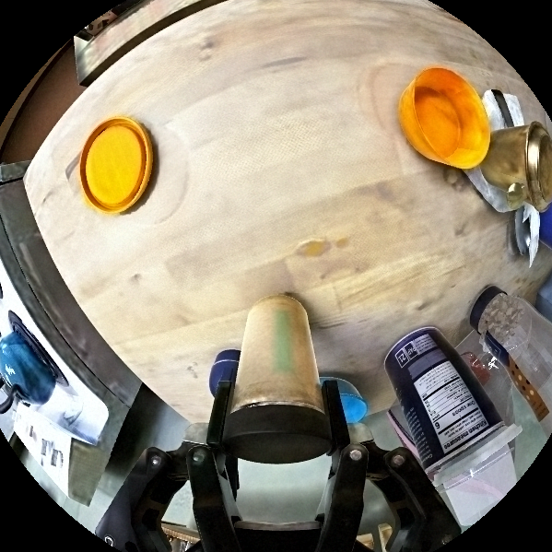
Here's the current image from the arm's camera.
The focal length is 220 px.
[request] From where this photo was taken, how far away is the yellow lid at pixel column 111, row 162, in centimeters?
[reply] 12.0 centimeters.
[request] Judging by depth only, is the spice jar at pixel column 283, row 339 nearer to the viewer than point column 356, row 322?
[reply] Yep.
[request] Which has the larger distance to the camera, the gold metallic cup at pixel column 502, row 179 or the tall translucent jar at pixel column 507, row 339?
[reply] The tall translucent jar.
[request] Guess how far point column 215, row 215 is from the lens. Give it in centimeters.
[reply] 14.9 centimeters.
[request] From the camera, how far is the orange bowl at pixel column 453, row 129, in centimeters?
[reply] 10.4 centimeters.
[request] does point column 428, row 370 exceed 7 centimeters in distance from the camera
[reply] Yep.
